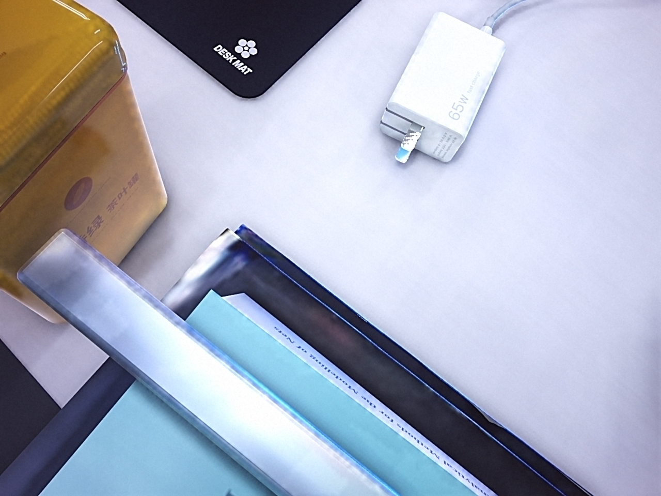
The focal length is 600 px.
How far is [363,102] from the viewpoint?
33.5 centimetres

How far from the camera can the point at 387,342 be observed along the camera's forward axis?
0.871 feet

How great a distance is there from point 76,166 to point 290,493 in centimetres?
12.7

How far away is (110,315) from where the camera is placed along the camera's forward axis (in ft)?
0.598

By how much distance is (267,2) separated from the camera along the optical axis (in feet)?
1.134

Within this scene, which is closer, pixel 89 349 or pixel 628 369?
pixel 89 349

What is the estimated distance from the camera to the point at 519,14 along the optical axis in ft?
1.215

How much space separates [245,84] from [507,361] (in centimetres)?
20.0

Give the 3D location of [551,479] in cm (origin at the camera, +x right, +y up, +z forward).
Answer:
(9.4, -9.9, 25.5)

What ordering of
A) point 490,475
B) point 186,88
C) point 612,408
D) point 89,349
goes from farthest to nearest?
point 186,88 > point 612,408 > point 89,349 > point 490,475

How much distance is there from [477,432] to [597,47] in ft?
0.855

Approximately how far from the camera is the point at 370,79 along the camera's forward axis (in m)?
0.341

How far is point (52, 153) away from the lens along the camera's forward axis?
0.603 ft

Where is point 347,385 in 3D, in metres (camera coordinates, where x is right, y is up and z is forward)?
(0.006, -0.052, 0.226)

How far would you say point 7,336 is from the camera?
0.270m

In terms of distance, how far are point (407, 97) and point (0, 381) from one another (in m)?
0.231

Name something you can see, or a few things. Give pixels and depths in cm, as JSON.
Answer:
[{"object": "dark book", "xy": [385, 381], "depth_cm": 23.9}, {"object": "white charger", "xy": [425, 94], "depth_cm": 30.4}]

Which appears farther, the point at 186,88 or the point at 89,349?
the point at 186,88
